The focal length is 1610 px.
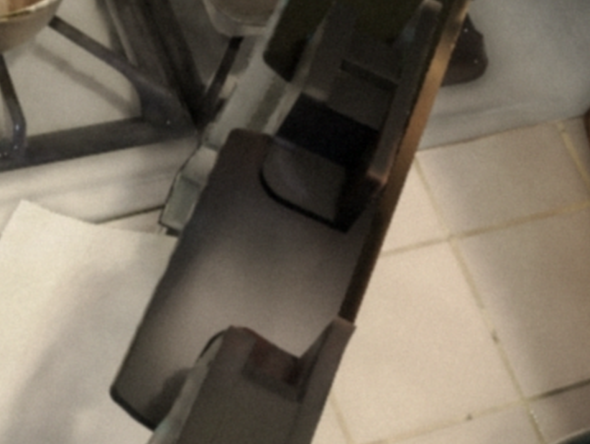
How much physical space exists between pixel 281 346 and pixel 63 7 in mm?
474

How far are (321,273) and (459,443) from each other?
319 mm

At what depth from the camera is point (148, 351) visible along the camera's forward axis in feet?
2.053

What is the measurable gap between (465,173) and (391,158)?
0.400 metres

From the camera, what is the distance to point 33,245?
0.919m

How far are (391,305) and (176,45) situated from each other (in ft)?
0.701

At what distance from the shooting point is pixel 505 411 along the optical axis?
3.195ft

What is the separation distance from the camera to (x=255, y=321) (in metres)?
0.647

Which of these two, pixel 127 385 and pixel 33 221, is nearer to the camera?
pixel 127 385

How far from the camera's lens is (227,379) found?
0.533m

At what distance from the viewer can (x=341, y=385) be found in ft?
3.110

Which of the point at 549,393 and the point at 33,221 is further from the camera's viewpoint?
the point at 549,393

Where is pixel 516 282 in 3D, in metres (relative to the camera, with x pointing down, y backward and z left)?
(0.037, -1.017, -0.138)

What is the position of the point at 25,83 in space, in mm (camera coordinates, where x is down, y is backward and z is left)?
(-88, -1018, 172)

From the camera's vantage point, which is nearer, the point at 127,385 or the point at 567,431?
the point at 127,385

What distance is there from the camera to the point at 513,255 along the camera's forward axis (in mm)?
1026

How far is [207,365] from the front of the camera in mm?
542
